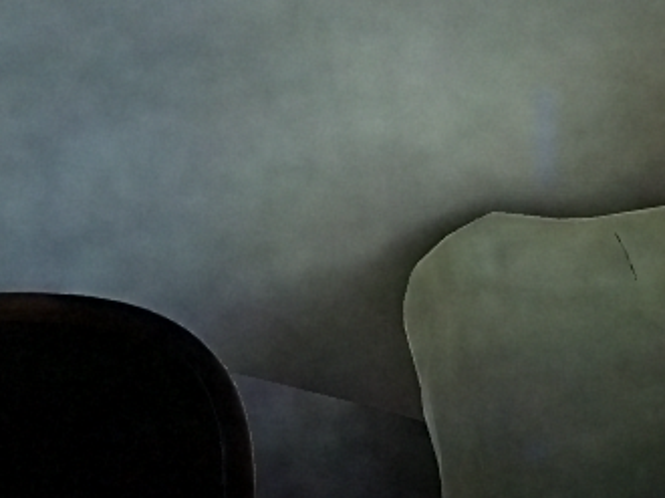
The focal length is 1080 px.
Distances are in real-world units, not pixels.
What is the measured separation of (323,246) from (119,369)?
1.106 ft

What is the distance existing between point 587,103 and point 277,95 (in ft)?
0.422

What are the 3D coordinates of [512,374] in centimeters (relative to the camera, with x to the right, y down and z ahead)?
(6.2, 4.3, 37.9)

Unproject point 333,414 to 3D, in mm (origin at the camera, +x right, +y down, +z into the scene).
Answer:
(0, 71, 469)

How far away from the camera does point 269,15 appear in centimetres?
42.5

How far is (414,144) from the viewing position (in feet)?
1.510

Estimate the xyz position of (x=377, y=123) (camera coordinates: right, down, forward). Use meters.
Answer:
(0.019, -0.053, 0.454)

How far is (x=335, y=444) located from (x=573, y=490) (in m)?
0.149

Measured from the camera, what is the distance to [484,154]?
46.3cm

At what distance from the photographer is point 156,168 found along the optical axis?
467 mm

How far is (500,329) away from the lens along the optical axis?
400mm

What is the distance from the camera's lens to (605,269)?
1.378 feet

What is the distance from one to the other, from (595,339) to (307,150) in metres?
0.147

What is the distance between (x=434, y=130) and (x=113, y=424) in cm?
31.2

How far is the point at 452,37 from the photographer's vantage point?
0.431 m

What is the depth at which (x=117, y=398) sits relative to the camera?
0.524 ft

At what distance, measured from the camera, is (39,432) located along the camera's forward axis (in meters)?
0.167

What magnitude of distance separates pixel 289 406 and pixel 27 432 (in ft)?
0.991
